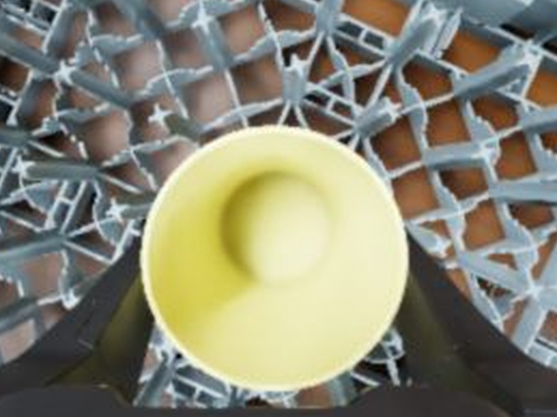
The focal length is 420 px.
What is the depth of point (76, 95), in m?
0.305
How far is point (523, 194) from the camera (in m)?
0.252
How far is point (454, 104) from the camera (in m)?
0.307
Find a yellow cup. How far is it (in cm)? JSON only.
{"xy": [222, 274], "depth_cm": 17.9}
